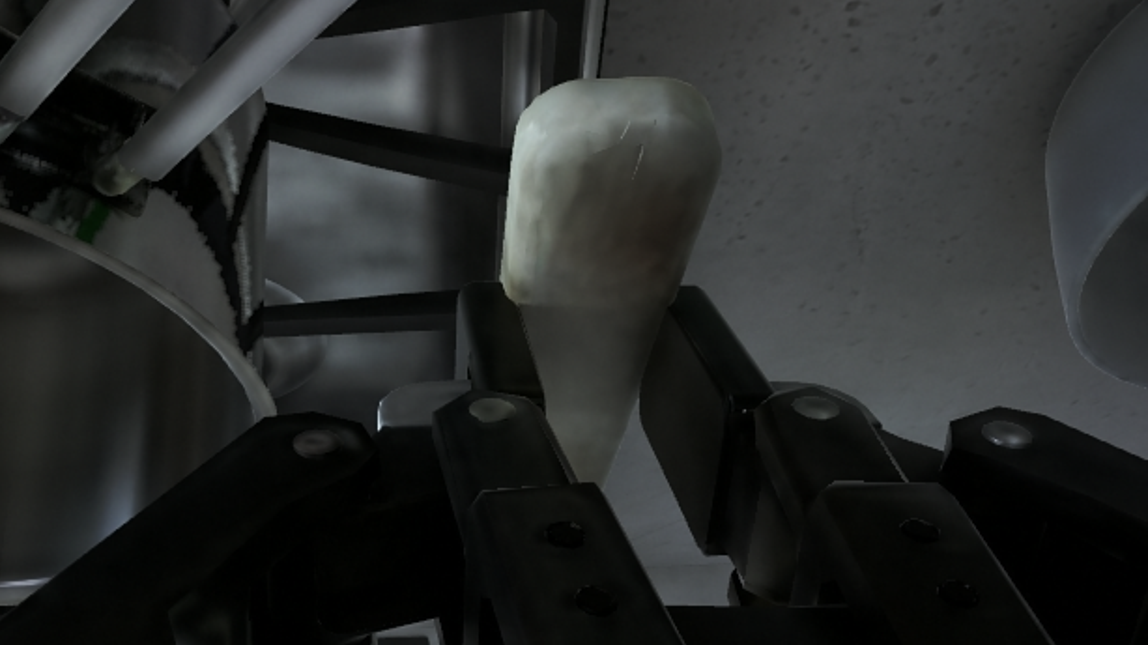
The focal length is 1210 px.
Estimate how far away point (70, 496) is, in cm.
32.2
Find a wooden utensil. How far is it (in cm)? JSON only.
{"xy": [606, 257], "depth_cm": 15.0}
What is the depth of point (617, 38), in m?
0.358
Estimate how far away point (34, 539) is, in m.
0.318
